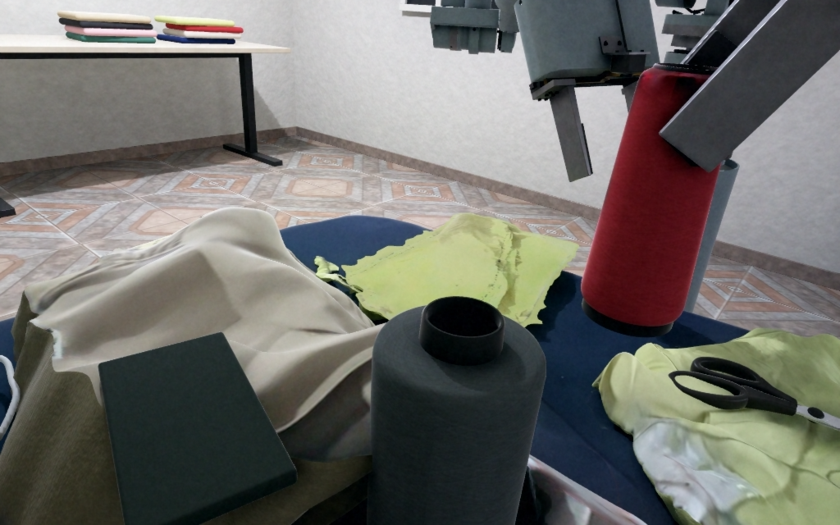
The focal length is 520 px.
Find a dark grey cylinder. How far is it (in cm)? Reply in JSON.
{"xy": [478, 428], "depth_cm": 19.1}
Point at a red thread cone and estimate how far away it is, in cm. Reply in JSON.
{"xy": [645, 280], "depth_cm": 27.1}
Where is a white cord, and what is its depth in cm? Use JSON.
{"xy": [12, 409], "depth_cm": 34.6}
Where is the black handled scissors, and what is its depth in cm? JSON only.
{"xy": [759, 396], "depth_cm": 39.6}
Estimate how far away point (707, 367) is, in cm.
43.7
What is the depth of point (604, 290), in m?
0.285
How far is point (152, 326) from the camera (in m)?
0.359
